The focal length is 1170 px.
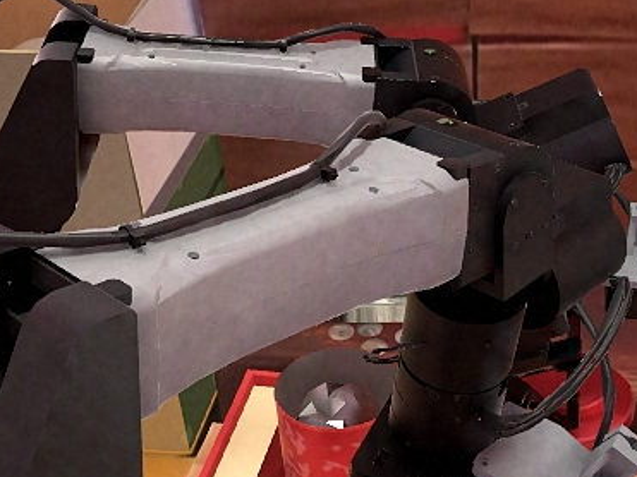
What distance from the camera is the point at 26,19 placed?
1212mm

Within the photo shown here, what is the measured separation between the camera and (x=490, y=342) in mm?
541

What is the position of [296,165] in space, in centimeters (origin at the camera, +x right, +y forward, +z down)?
(-2.2, 115.5, -7.2)

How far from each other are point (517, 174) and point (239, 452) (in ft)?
1.565

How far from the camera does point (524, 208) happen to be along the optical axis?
0.510 metres

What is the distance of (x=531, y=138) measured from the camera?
731mm

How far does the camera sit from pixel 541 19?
3.342 feet

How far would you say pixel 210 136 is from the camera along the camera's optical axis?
1.171m

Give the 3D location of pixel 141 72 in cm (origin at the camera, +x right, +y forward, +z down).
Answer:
(-10.7, 69.7, -10.0)

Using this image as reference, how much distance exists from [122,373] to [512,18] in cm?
73.7

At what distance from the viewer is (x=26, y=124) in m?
0.696

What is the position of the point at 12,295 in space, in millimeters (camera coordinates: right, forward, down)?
(-108, 407, 20)

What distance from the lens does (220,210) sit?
42.3cm

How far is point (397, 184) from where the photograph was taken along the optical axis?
1.543 ft
